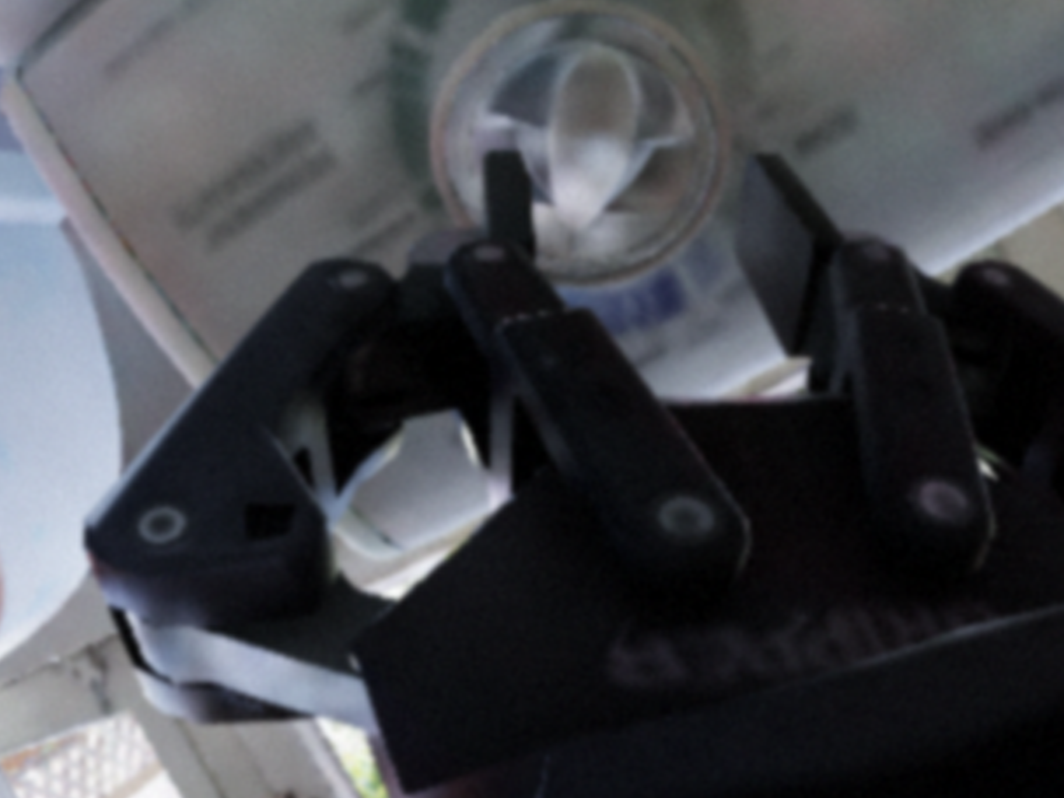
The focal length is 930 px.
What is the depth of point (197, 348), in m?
0.240
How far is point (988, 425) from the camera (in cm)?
12.7
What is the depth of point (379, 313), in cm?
11.6
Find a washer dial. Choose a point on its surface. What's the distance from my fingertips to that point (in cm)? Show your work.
Where the fingertips would meet: at (629, 195), depth ≈ 17.1 cm
Washer dial: at (649, 127), depth ≈ 18.7 cm
Ahead = object depth − fingertip depth = 18.7 − 17.1 = 1.6 cm
Right of the fingertips ≈ 0.8 cm
Down from the fingertips ≈ -1.7 cm
Total distance = √(ahead² + right² + down²) = √(1.6² + 0.8² + (-1.7)²) = 2.5 cm
